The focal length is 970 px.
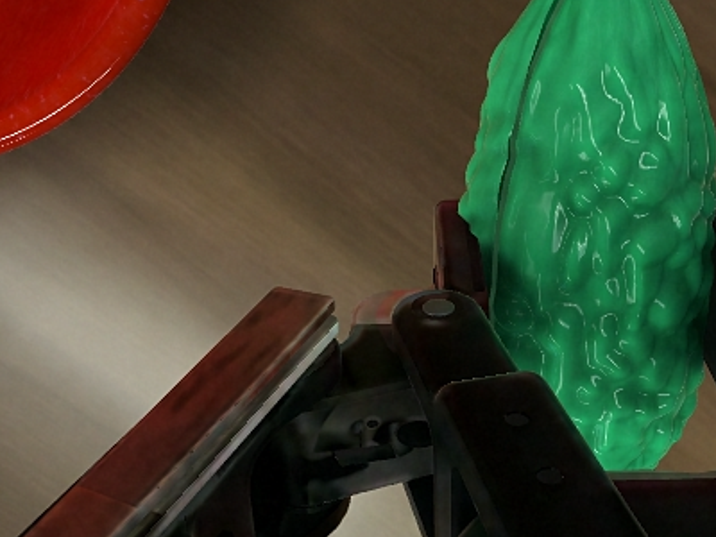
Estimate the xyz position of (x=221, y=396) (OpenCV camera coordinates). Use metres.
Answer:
(-0.014, 0.014, 0.104)

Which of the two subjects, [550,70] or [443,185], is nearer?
[550,70]

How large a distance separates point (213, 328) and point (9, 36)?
0.09 metres

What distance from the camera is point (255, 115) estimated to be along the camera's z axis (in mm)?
237

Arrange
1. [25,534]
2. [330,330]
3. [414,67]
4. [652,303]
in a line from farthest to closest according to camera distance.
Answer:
1. [414,67]
2. [652,303]
3. [330,330]
4. [25,534]

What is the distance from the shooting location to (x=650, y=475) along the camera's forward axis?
0.323 feet

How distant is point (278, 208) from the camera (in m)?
0.25

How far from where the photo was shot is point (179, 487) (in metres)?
0.09

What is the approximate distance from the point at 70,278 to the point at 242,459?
18.0 cm

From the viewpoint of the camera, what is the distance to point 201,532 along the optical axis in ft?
0.32

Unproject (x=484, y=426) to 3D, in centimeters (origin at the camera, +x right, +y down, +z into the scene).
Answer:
(1.2, 1.6, 9.5)

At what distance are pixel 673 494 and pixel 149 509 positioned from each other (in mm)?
51

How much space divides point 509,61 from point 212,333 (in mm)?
150

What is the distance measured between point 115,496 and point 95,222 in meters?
0.18

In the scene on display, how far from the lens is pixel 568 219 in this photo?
0.451ft

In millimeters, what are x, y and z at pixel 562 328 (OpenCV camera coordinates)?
(30, 9, 142)

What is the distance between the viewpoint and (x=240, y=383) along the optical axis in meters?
0.10

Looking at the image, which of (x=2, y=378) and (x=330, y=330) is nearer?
(x=330, y=330)

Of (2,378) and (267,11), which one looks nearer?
(267,11)

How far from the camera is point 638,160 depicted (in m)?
0.13

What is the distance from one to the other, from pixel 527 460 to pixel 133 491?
0.04 meters

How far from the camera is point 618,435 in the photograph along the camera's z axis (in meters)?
0.15

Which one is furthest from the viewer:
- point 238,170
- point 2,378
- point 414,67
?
point 2,378
